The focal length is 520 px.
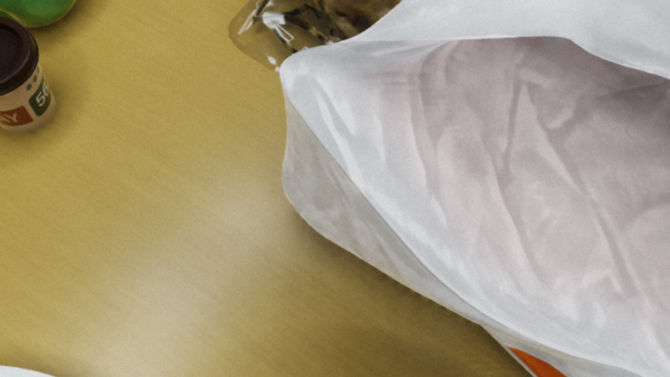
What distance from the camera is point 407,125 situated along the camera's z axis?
27.2 cm

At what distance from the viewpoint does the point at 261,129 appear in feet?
1.122

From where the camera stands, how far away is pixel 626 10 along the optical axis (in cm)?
25.1

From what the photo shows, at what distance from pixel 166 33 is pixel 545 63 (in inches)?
10.14

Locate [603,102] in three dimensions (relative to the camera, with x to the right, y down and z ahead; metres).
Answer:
(0.181, -0.058, 0.362)

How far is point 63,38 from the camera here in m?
0.355

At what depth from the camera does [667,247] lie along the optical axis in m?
0.324

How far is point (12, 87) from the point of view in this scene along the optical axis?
0.278 m

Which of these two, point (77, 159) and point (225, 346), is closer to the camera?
point (225, 346)

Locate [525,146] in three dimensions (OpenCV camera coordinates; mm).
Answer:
(118, -26, 330)

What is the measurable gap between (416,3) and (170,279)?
0.199 m

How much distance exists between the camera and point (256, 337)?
0.286m

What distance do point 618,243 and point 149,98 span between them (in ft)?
1.004

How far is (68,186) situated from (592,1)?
30.3cm

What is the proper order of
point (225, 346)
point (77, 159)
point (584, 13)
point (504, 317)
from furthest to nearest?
1. point (77, 159)
2. point (225, 346)
3. point (584, 13)
4. point (504, 317)

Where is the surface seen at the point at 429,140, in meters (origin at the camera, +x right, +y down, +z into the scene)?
(0.051, -0.026, 0.284)

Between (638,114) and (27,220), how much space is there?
1.304 feet

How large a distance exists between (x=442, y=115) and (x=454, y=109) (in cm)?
1.2

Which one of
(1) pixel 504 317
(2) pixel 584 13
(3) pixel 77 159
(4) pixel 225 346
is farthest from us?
(3) pixel 77 159

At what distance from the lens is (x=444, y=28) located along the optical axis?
9.72 inches

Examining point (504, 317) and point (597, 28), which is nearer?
point (504, 317)

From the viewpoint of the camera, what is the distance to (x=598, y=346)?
0.251 meters

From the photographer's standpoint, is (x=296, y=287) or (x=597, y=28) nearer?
(x=597, y=28)
